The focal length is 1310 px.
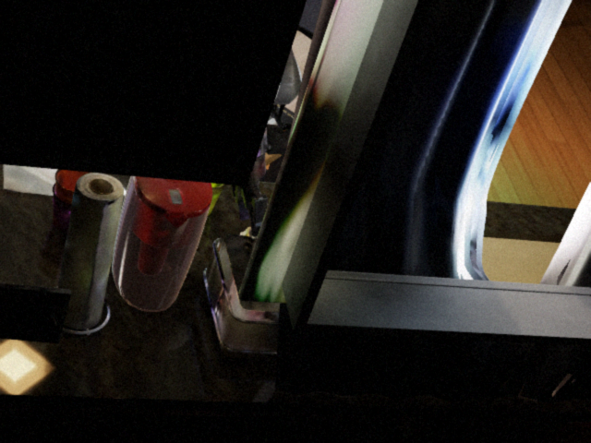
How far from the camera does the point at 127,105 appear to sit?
5.985ft

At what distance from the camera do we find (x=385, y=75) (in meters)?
1.753

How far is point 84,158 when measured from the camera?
186.4cm

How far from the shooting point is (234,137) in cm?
189.7

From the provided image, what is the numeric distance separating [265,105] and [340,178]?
151mm

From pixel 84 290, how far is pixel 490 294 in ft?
2.294

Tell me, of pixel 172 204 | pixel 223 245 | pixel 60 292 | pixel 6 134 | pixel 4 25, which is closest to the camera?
pixel 4 25

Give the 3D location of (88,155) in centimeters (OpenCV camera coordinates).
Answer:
(-29.6, -9.4, 186.9)

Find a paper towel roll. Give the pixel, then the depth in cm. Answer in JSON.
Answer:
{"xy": [102, 193], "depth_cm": 218.6}

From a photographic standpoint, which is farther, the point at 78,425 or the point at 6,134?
the point at 78,425

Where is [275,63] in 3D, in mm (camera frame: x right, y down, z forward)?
(-28, -220, 1822)

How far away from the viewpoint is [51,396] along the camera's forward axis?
86.74 inches

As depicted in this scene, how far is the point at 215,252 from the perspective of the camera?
241.7 cm

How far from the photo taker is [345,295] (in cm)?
211.2

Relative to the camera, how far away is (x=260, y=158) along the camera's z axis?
250.7cm

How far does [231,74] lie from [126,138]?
179mm

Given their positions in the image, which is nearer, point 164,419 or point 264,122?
point 264,122

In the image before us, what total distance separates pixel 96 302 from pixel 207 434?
0.311 metres
